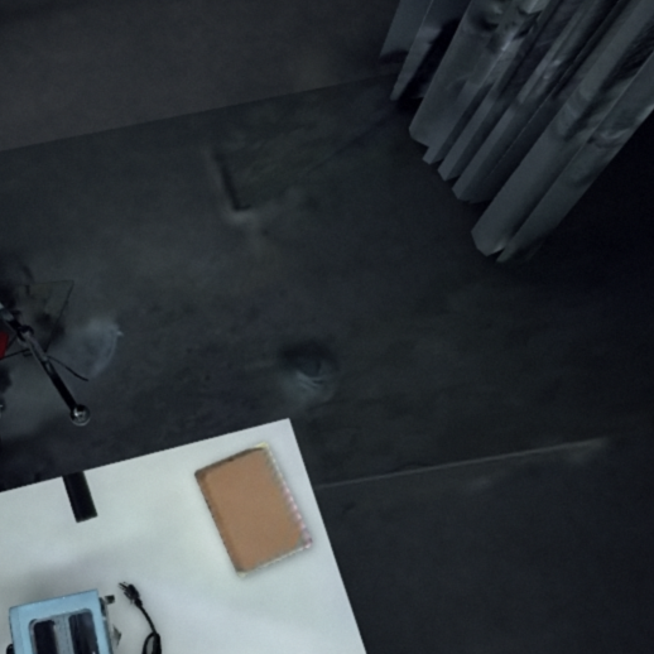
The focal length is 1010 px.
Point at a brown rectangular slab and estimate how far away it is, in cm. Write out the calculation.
Position in the image: (245, 527)
Edge pixels: (229, 456), (276, 561)
Size in pixels = √((276 - 229)² + (561 - 456)²) = 115 px
Physical size ≈ 26.7 cm
Distance from the camera = focal length · physical size / size in pixels = 1010 · 26.7 / 115 = 234.5 cm
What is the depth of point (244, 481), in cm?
237.1
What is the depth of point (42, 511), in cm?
229.6
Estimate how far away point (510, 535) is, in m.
3.219
